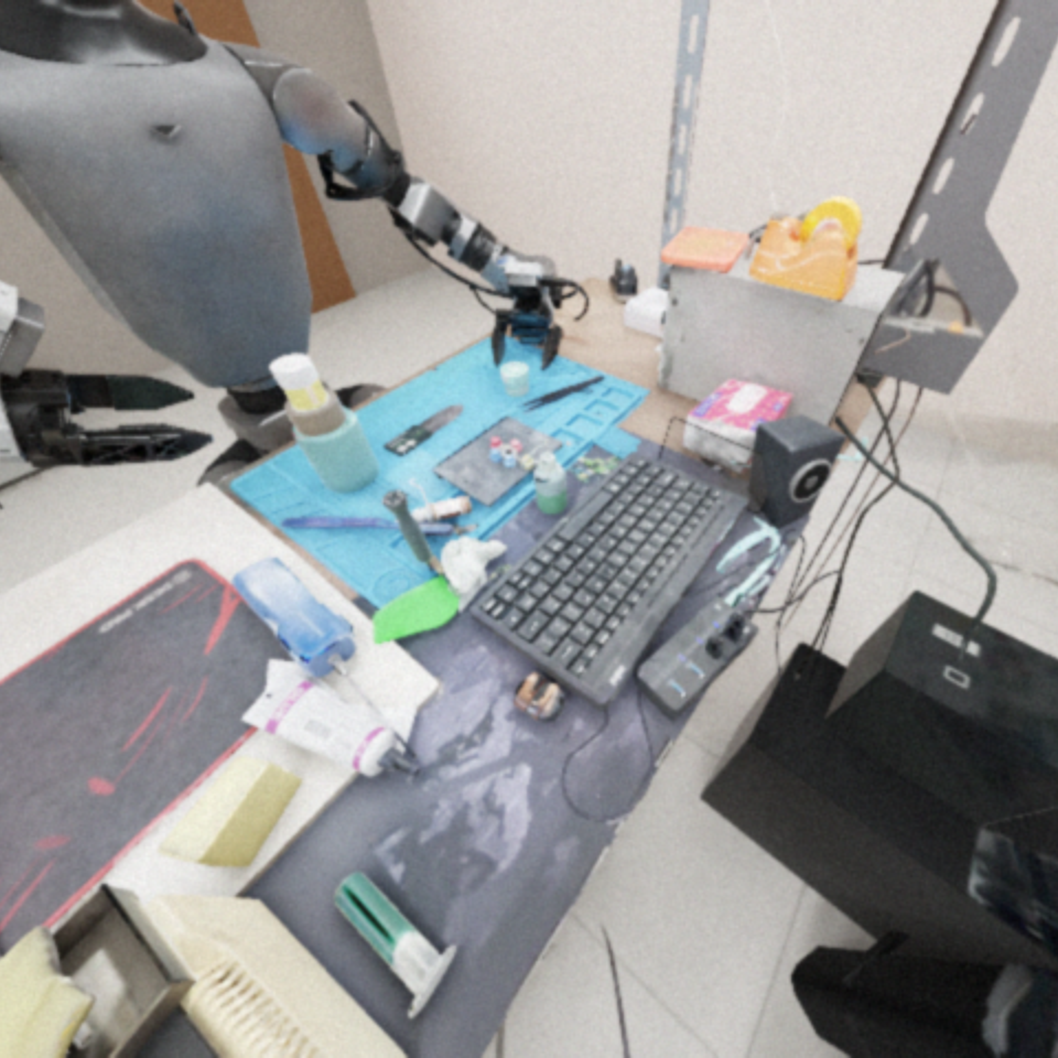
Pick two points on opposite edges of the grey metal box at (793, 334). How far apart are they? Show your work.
Actual span ≈ 23.3 cm
Endpoints: (668, 295), (867, 358)
Span in the image = √((867 − 668)² + (358 − 295)²) = 209 px
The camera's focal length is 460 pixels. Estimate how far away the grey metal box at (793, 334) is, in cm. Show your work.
Depth = focal length × actual span / span in the image = 460 × 23.3 / 209 = 51.3 cm
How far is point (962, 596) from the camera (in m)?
1.282
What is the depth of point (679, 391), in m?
0.625
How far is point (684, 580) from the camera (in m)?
0.413
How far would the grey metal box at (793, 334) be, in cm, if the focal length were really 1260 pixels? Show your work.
Depth = focal length × actual span / span in the image = 1260 × 23.3 / 209 = 140.5 cm
